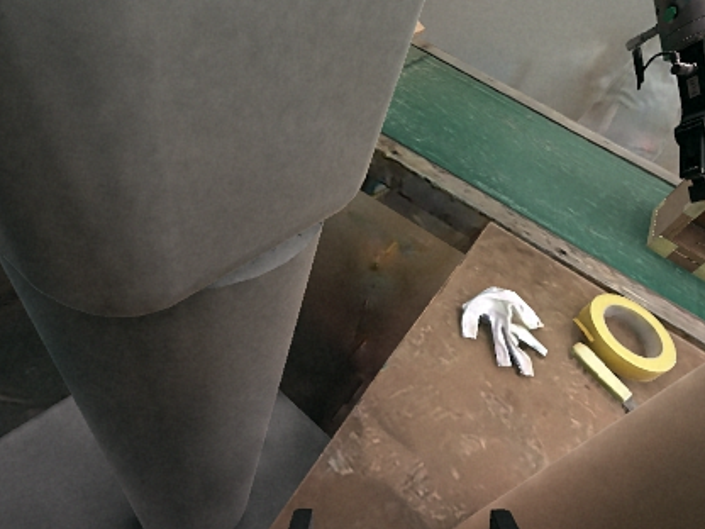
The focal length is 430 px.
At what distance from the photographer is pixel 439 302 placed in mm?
472

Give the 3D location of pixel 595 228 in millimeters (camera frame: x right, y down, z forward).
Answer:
(383, -53, 667)

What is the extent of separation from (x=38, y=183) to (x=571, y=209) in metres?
0.720

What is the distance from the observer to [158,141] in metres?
0.120

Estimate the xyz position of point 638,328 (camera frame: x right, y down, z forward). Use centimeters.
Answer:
(36.1, 8.2, 51.9)

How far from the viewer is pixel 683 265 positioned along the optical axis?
650mm

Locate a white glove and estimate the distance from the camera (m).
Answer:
[495,307], 0.468 m

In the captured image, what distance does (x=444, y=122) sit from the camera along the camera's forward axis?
0.778 m

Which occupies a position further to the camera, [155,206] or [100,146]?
[155,206]

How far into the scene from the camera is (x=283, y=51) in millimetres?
136

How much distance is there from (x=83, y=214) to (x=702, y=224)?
898 mm

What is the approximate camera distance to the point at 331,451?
1.065 feet

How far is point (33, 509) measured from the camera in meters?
0.607

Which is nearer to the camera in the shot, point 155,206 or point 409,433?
point 155,206

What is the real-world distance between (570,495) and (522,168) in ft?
2.169

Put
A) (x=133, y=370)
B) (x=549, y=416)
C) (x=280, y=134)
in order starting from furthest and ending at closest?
1. (x=549, y=416)
2. (x=133, y=370)
3. (x=280, y=134)

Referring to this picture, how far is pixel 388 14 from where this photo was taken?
0.166 meters

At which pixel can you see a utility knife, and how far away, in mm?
(605,377), 445 mm
